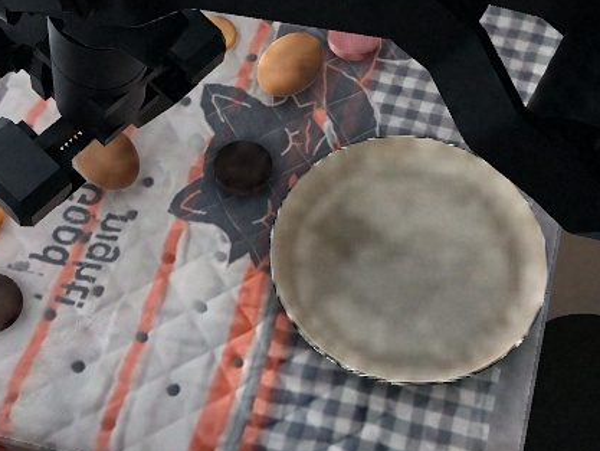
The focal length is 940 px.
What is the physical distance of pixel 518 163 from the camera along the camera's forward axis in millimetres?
371

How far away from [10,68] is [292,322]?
0.24 meters

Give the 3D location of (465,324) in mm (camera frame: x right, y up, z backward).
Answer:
(116, -69, -658)

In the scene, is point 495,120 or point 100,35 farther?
point 100,35

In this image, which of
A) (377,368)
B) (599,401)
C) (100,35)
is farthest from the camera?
(599,401)

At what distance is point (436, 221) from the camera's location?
69.9 cm

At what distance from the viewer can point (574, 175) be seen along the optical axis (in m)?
0.36

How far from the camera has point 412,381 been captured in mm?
620

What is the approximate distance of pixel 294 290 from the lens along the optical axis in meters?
0.66

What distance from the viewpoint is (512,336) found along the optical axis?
641 mm

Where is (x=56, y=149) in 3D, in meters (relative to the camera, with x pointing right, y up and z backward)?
(-0.156, 0.049, -0.607)

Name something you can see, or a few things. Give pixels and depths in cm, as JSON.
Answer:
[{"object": "brown egg", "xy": [278, 78], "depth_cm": 72.5}, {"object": "round plate", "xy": [373, 238], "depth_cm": 69.1}, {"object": "dark brown round cookie", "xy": [232, 163], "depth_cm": 71.4}]

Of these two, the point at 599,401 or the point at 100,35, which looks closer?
the point at 100,35

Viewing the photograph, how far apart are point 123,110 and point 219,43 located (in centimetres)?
9.6

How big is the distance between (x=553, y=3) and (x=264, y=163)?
34.5cm

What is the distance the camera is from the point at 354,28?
15.41 inches

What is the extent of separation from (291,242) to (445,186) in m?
0.13

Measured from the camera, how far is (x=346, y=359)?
0.64 m
